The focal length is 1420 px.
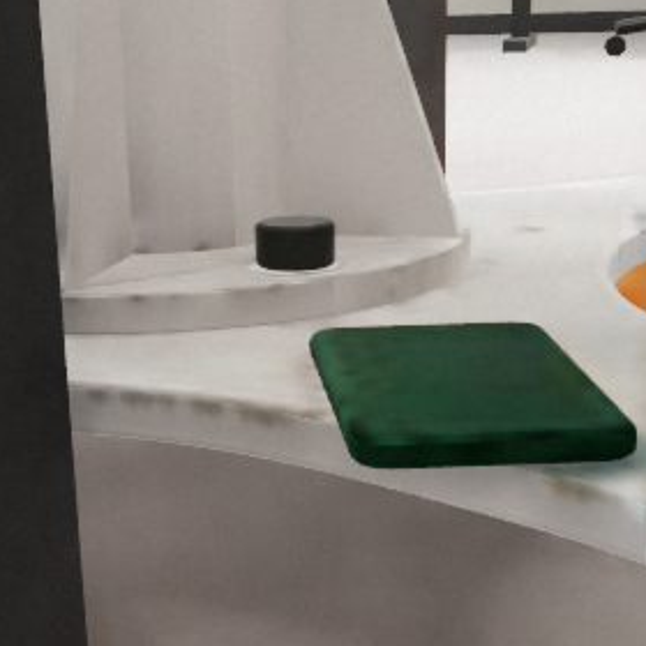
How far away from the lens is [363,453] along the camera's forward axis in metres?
0.292

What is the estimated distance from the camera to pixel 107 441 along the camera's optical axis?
64.9 centimetres

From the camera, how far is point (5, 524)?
1.054ft

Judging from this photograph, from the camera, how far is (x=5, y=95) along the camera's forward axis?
1.040 ft

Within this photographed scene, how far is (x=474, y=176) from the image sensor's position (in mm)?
1558

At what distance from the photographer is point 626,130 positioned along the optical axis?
2007mm

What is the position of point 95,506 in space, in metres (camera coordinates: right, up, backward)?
(-0.091, -0.074, -0.564)

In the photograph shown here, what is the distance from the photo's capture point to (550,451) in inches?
11.47

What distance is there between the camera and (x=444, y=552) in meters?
0.511

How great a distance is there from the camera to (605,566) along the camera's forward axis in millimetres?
497
